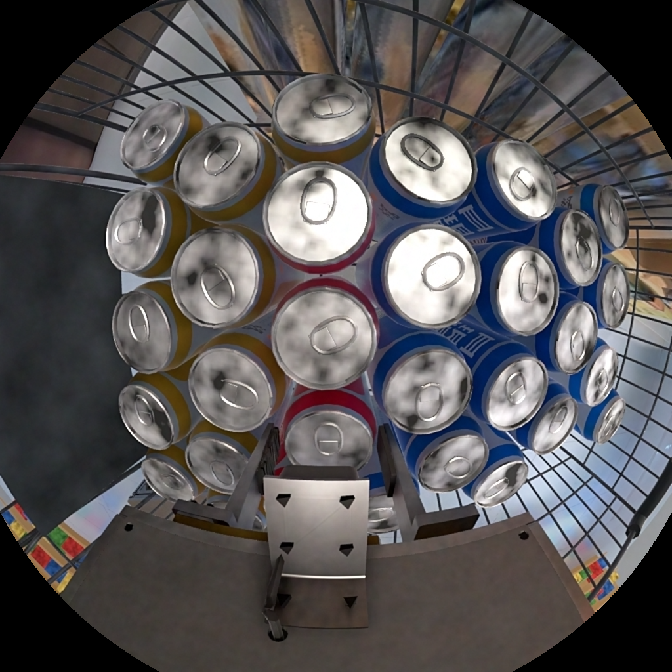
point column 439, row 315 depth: 13.3 centimetres
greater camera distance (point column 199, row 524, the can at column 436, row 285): the can at column 436, row 285
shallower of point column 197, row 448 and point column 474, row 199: point column 474, row 199
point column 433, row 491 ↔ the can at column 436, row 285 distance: 14.6 centimetres
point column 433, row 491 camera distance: 16.0 centimetres
